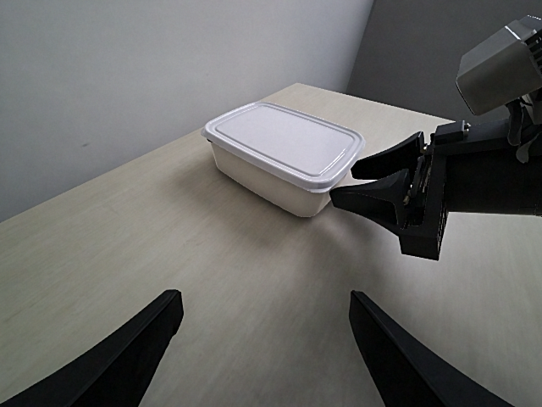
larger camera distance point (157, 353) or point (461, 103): Point (461, 103).
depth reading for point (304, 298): 15.9 centimetres.
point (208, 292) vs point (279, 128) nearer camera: Point (208, 292).
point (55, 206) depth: 21.7 centimetres.
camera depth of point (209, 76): 32.2 centimetres.
